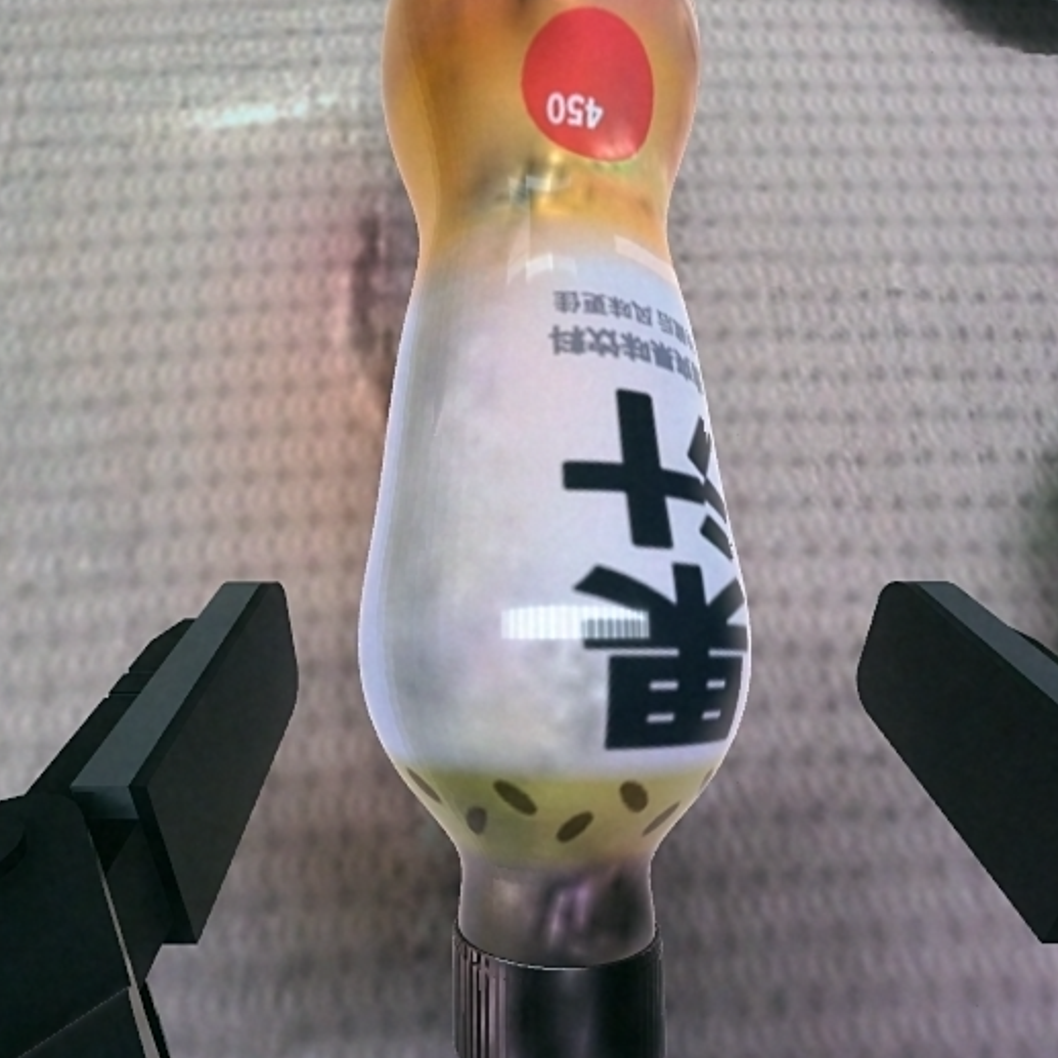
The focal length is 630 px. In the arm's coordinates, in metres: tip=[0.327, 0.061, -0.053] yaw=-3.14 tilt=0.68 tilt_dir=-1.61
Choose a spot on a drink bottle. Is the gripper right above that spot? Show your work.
Drink bottle: at (541, 107)
Where the gripper would land: (544, 629)
Error right in the image ≈ -0.005 m
Error up in the image ≈ 0.081 m
Image right, in the arm's axes = (cos(yaw), sin(yaw)) = (cos(-3.14), sin(-3.14)) = (-1.000, -0.002)
Image up, in the arm's axes = (-sin(yaw), cos(yaw)) = (0.002, -1.000)
Move = error right · image right + error up · image up = -0.005 · (-1.000, -0.002) + 0.081 · (0.002, -1.000) = (0.005, -0.081) m
Goal = tip + move = (0.327, 0.061) + (0.005, -0.081) = (0.332, -0.020) m
Length of the move = √(0.005² + (-0.081)²) = 0.081 m
Lined up (within 0.02 m)? 0.081 ≥ 0.02, so no
